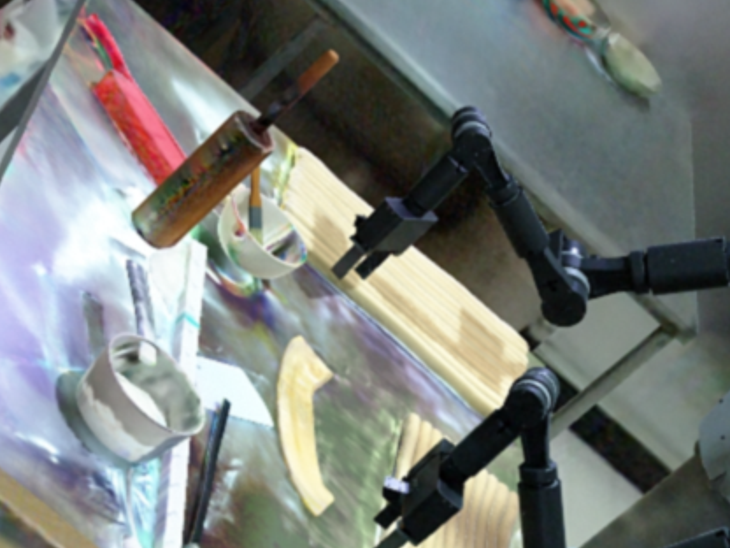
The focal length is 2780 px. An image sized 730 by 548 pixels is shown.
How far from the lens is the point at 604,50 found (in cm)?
618.0

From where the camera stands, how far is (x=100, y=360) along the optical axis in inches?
143.54

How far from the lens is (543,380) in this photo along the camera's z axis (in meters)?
3.729

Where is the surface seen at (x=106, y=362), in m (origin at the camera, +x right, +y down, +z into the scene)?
(-0.338, 0.116, 3.631)

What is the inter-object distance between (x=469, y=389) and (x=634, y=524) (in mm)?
430

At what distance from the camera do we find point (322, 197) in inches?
181.22

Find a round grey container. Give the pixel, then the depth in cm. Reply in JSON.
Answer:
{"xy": [139, 364], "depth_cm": 375.3}

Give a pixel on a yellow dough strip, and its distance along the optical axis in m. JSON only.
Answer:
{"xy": [302, 448], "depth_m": 4.025}

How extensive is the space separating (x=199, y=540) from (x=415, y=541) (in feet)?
0.978

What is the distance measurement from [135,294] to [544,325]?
2.555m

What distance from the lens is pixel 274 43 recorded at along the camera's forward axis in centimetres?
614.1

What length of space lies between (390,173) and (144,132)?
1.929 metres

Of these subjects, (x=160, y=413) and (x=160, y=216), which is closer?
(x=160, y=413)

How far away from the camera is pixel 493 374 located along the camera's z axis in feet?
15.259

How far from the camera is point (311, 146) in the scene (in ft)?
19.967

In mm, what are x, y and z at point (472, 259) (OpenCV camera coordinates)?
(240, -33, 6186)

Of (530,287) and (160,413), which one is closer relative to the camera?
(160,413)

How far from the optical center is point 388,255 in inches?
174.36
